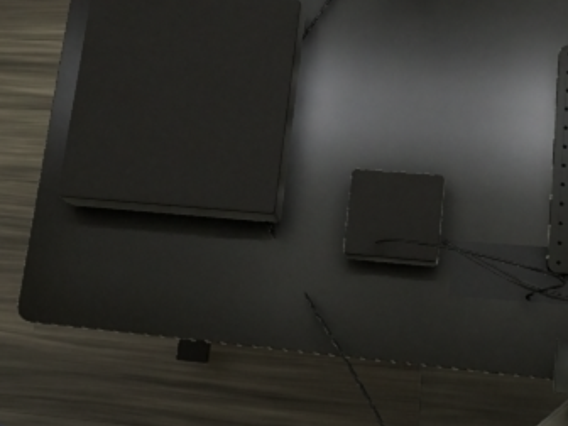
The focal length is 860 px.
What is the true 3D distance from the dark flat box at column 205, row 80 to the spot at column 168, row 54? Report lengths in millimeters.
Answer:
66 mm
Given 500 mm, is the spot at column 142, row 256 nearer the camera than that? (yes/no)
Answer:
no
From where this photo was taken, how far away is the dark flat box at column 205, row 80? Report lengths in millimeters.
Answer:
1154 mm
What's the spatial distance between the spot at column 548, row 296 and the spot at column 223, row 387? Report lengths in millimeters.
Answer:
993 mm
